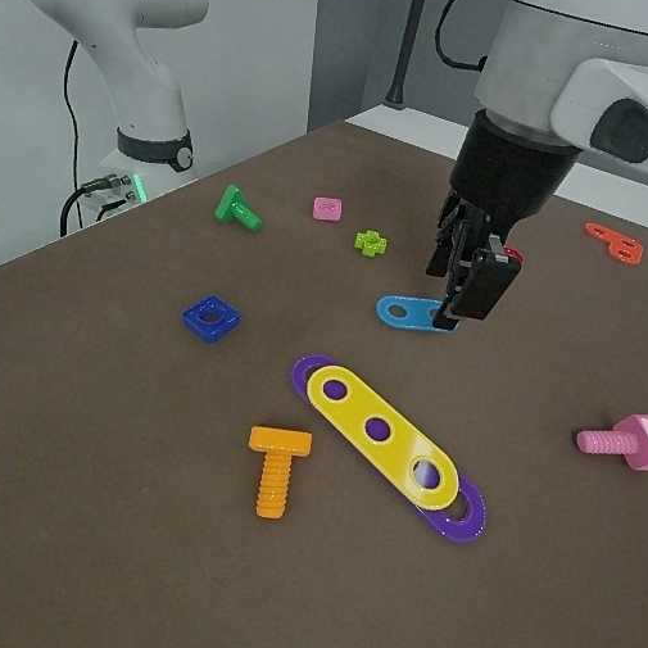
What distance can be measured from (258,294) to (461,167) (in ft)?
0.806

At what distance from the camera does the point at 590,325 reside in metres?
0.438

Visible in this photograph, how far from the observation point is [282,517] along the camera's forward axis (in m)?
0.240

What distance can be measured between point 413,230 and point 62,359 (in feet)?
1.592

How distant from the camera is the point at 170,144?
596mm

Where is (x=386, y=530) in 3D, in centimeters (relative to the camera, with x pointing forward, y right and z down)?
(24.2, 4.7, 15.2)

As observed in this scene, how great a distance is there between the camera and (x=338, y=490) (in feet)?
0.843

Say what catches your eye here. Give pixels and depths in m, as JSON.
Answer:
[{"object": "blue plate", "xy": [417, 321], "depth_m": 0.391}, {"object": "pink screw", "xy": [643, 447], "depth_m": 0.283}, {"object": "long purple plate", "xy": [299, 381], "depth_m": 0.315}, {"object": "orange screw", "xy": [284, 445], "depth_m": 0.233}, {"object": "green screw", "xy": [223, 212], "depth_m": 0.469}, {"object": "orange red angled plate", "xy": [608, 234], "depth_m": 0.626}]

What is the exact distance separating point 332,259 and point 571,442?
337 millimetres

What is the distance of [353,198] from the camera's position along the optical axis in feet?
1.931

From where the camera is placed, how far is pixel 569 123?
179 mm

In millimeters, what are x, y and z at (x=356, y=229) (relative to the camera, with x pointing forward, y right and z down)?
(521, 51, -148)

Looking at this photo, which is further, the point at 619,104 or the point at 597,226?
the point at 597,226

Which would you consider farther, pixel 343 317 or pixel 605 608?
pixel 343 317

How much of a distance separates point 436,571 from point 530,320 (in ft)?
1.079

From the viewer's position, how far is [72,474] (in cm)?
24.3

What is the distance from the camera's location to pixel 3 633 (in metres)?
0.186

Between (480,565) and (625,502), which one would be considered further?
(625,502)
